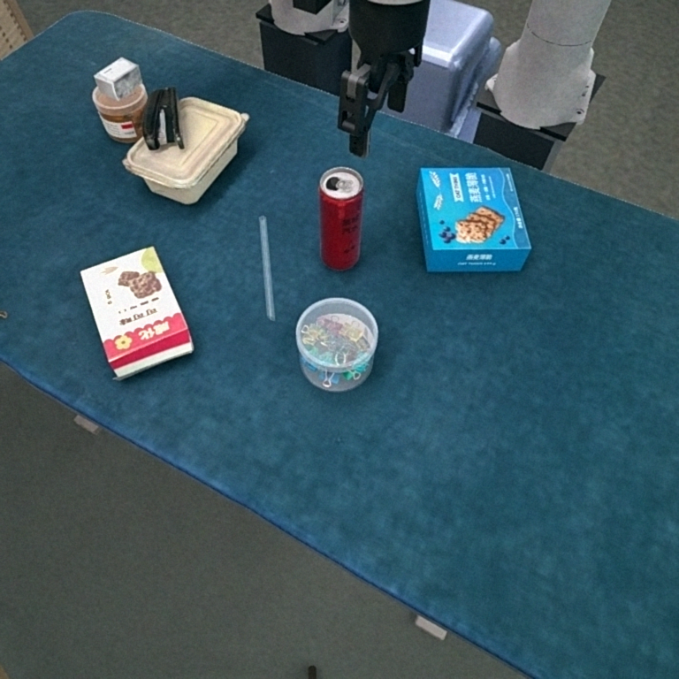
more distant of the small white box at 121,75 / pixel 164,278 - the small white box at 121,75
deeper object, pixel 461,57 vs the red soda can at 338,209 - pixel 461,57
pixel 478,247 depth value - 73.7 centimetres
the blue cookie box at 482,200 distance to camera - 78.3 centimetres
